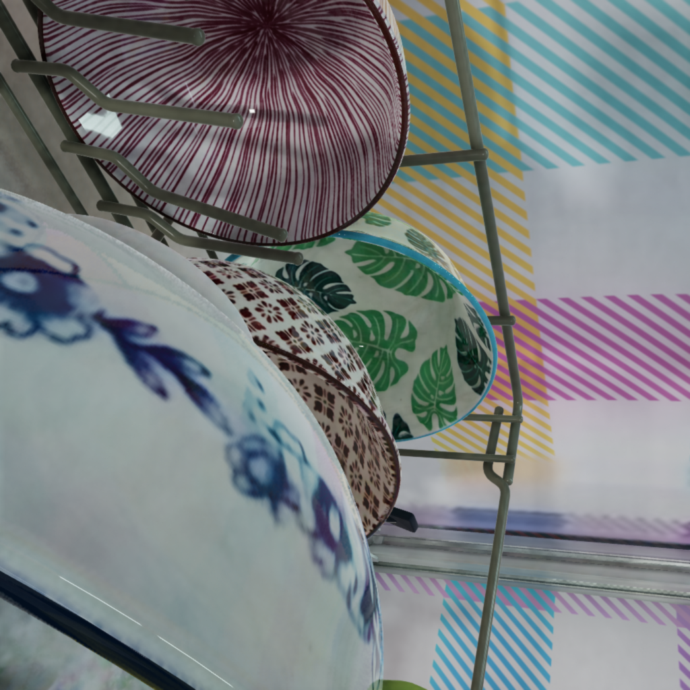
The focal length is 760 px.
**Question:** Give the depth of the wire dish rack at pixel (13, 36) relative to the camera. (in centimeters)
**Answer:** 22.7cm

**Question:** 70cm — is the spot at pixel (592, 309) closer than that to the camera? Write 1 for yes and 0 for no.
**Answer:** 1

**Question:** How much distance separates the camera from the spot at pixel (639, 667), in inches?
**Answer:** 21.7in

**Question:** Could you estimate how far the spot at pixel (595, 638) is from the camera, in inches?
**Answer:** 22.6in

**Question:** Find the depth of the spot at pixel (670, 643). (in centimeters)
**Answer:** 55.7cm

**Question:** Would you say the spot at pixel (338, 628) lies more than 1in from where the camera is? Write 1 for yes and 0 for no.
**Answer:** 1

